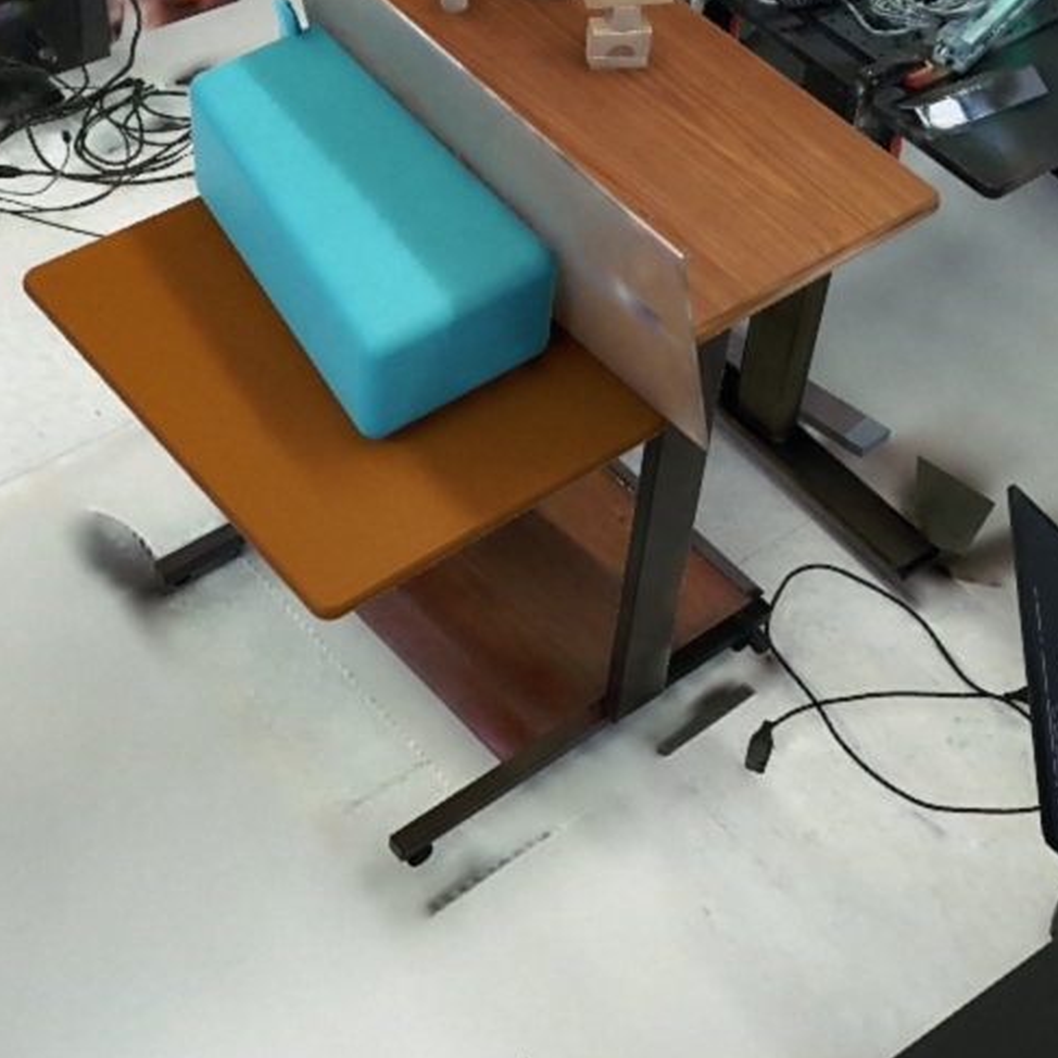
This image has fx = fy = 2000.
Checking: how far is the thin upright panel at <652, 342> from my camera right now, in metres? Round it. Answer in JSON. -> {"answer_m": 1.8}
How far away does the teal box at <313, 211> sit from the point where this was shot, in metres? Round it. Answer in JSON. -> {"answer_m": 1.9}
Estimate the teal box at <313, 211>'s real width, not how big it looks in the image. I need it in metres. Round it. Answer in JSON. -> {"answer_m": 0.2}
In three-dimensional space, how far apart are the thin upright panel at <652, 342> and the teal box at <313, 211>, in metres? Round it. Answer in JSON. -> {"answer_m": 0.3}
